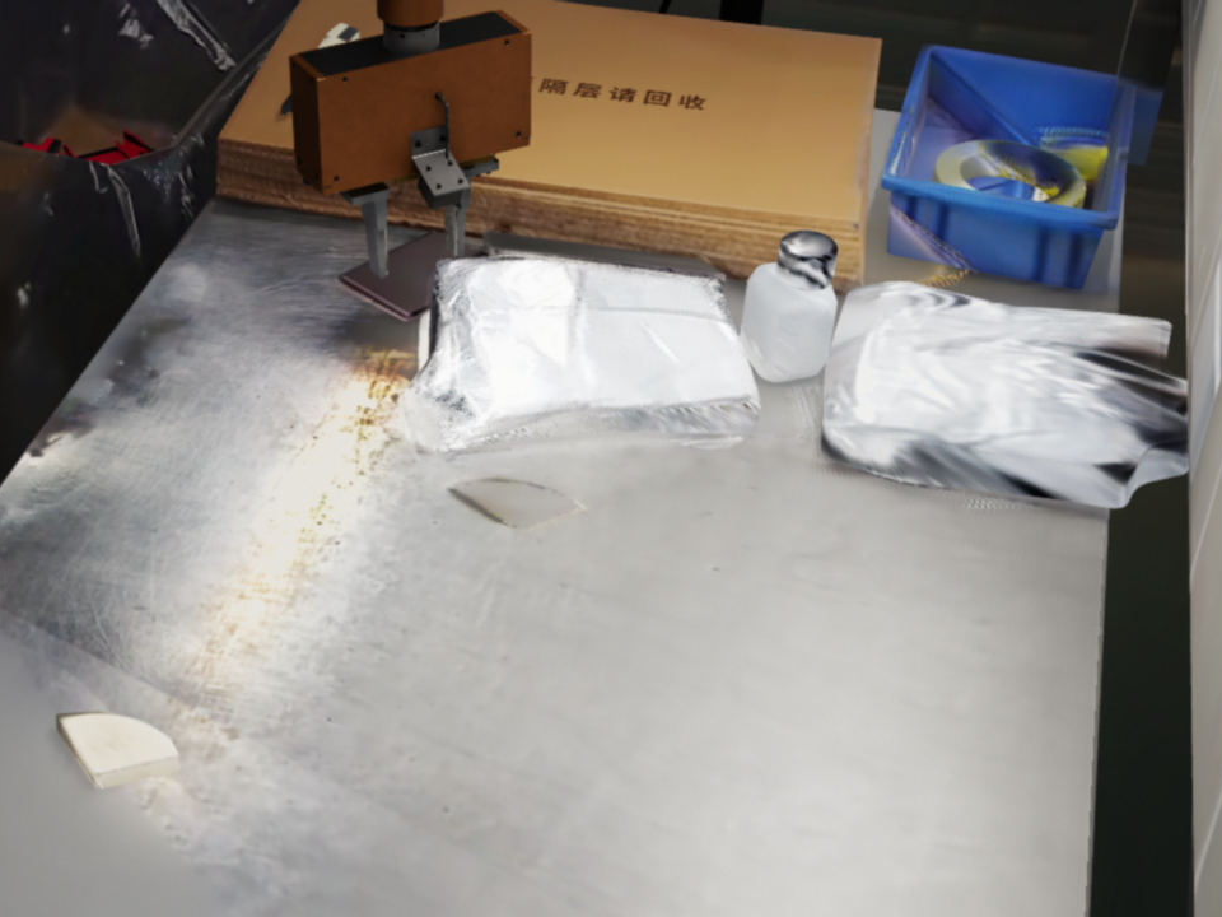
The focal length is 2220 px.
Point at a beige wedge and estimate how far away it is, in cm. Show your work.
Position in the image: (120, 760)
Edges: (71, 751), (174, 744)
Size in pixels = √((174 - 71)² + (751 - 744)²) = 103 px
True size ≈ 5.7 cm
Distance = focal length · true size / size in pixels = 2220 · 5.7 / 103 = 122.9 cm
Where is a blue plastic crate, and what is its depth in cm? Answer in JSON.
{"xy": [948, 93], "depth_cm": 186.3}
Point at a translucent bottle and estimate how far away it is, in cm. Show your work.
Position in the image: (775, 338)
Edges: (742, 316), (832, 332)
Size in pixels = √((832 - 742)² + (332 - 316)²) = 91 px
True size ≈ 6.5 cm
Distance = focal length · true size / size in pixels = 2220 · 6.5 / 91 = 158.6 cm
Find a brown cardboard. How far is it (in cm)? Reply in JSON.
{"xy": [712, 240], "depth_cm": 166.3}
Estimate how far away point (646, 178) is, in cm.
168.4
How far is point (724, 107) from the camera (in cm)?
178.7
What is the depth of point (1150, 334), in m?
1.543
